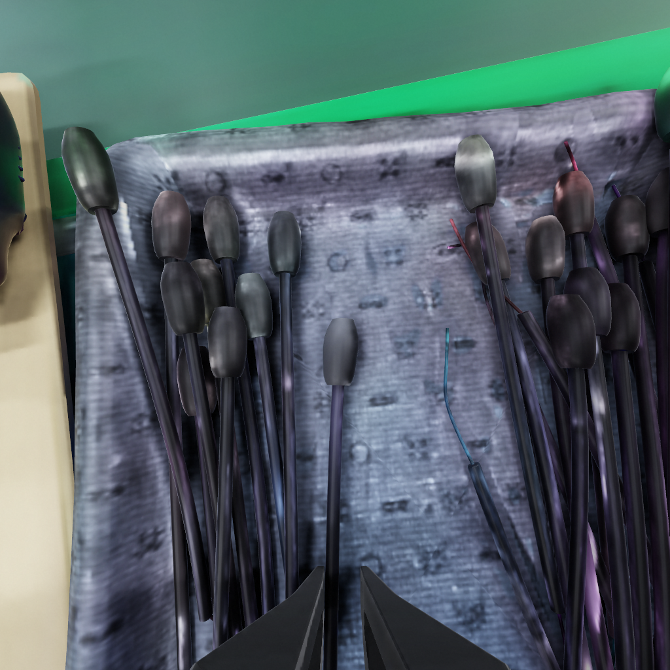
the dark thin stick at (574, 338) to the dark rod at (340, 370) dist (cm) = 8.4
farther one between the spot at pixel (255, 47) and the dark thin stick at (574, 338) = spot at pixel (255, 47)
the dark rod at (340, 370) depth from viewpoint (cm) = 12.8
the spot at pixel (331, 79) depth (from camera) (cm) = 19.7
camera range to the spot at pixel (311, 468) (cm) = 13.5
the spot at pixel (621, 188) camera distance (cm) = 15.0
